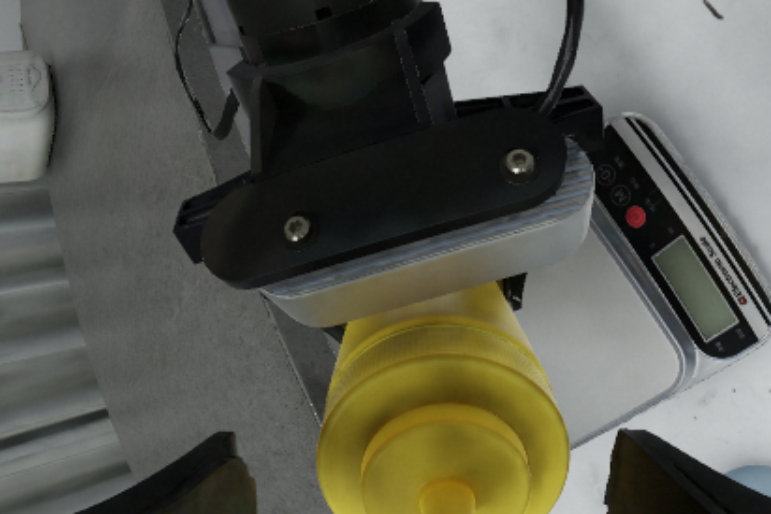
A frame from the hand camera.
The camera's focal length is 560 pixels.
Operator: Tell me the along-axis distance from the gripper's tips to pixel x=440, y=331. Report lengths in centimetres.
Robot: approximately 2 cm
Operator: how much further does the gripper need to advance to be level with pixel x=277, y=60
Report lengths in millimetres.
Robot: approximately 48 mm
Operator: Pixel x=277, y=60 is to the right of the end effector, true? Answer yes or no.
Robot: no
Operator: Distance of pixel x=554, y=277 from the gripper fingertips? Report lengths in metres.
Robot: approximately 0.21 m
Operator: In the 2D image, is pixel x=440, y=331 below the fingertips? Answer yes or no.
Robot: no
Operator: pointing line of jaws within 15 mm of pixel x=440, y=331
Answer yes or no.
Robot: no
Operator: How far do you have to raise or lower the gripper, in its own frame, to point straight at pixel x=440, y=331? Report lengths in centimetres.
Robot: up by 3 cm
